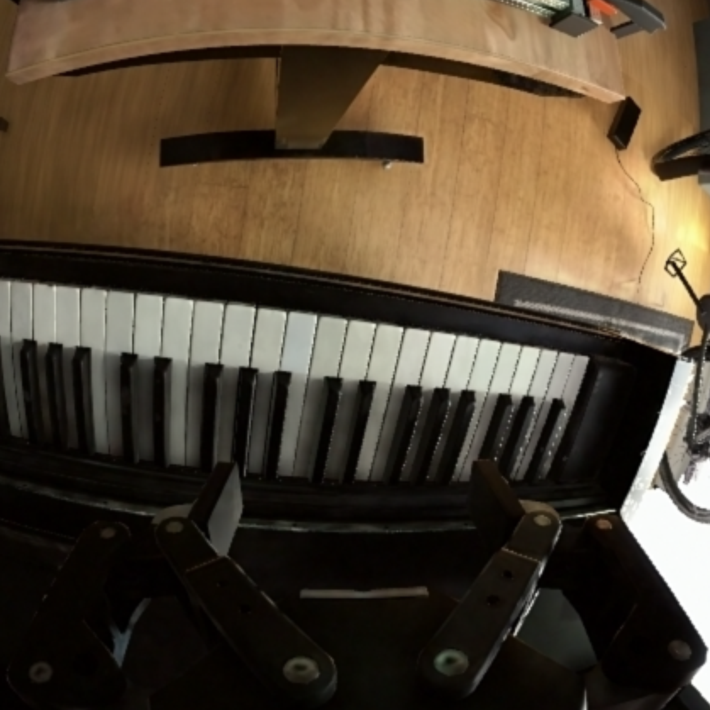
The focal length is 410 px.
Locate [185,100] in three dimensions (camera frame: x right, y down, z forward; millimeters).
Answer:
(-429, -655, 852)

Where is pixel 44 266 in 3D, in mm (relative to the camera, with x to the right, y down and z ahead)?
(-259, -74, 270)

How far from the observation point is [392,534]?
30.9 centimetres

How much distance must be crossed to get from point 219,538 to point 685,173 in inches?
55.18

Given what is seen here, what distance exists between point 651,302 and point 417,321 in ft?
4.91

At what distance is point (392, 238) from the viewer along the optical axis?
3.483 feet

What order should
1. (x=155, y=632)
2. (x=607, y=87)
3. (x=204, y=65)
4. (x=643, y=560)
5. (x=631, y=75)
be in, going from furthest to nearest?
1. (x=631, y=75)
2. (x=204, y=65)
3. (x=607, y=87)
4. (x=155, y=632)
5. (x=643, y=560)

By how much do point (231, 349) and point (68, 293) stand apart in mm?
141

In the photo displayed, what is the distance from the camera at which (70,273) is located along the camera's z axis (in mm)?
277

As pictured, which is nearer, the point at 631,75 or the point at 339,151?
the point at 339,151

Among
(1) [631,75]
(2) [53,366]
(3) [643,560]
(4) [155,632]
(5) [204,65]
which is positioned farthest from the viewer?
(1) [631,75]

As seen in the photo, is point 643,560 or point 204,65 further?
point 204,65

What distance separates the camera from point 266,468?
0.33 meters

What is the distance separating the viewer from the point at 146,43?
0.760 ft

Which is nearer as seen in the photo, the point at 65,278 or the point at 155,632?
the point at 155,632

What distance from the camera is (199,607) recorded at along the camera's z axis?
0.07m

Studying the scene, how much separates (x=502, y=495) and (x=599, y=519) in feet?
0.10

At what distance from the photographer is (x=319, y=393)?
1.086 ft

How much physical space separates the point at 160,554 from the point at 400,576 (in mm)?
242

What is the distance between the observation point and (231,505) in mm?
129

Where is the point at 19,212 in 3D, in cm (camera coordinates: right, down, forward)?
(-92.0, -39.4, 81.6)

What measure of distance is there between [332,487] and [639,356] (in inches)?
14.26

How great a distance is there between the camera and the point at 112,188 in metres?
0.87
